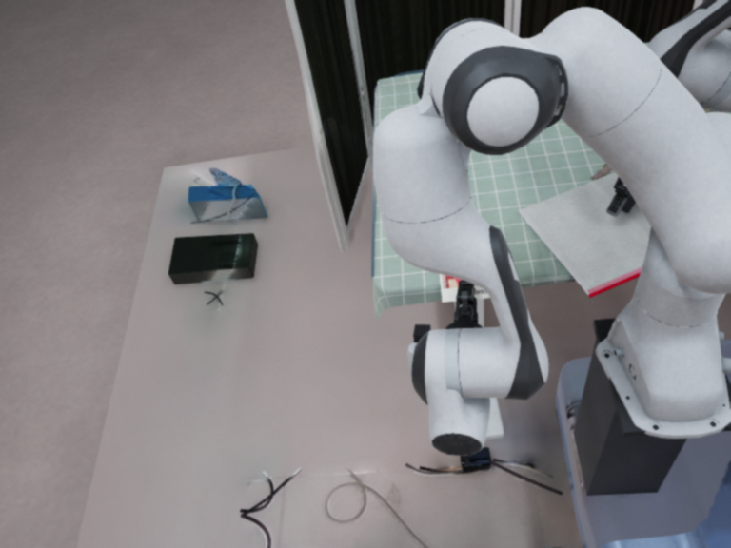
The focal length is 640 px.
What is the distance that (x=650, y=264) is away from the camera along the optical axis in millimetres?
856

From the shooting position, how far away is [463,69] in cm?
59.9

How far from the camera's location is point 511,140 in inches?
24.04

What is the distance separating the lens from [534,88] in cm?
58.7

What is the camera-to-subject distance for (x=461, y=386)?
2.795 ft

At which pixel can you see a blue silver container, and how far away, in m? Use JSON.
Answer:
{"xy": [204, 199], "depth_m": 2.371}

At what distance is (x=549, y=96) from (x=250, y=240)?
177.0 centimetres

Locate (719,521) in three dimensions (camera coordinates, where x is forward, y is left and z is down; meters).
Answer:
(1.160, -0.644, 0.451)

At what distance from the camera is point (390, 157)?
688 mm

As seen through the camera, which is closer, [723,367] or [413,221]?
[413,221]

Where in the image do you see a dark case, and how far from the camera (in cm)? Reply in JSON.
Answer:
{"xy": [244, 247], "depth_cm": 225.1}

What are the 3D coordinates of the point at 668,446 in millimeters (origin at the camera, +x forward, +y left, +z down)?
(1139, -542, 309)

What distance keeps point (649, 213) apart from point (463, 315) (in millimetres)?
379

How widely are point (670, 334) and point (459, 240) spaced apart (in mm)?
381

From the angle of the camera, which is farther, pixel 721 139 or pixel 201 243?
pixel 201 243

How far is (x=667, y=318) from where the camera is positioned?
2.878 feet

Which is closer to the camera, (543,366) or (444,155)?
(444,155)

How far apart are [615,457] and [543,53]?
33.16 inches

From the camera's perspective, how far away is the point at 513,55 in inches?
23.14
